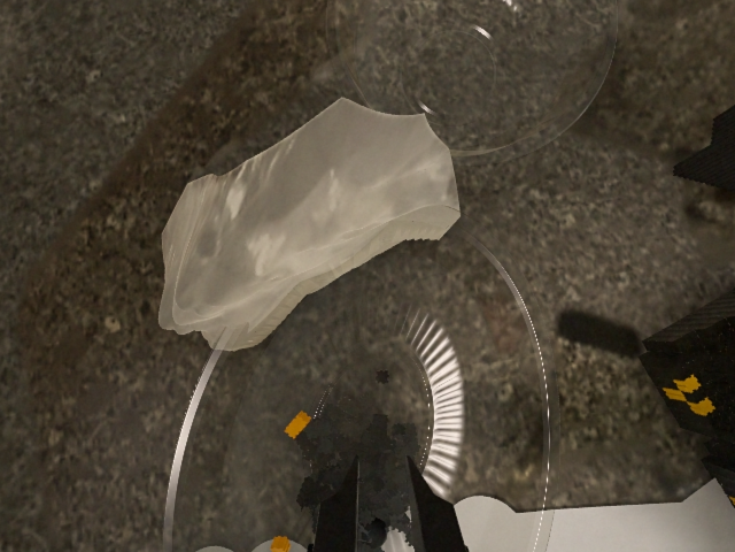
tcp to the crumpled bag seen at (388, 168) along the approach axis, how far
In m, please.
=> Close to 0.02 metres.
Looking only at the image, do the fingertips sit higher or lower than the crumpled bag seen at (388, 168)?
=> In the image, the fingertips appear lower than the crumpled bag seen at (388, 168).
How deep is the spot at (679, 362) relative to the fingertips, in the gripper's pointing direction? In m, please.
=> Roughly 0.05 metres.
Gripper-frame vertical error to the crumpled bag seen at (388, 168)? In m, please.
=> Shift 0.12 metres up.
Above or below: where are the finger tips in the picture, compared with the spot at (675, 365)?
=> In the picture, the finger tips are below the spot at (675, 365).
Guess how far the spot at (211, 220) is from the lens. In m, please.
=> Looks like 0.17 metres.
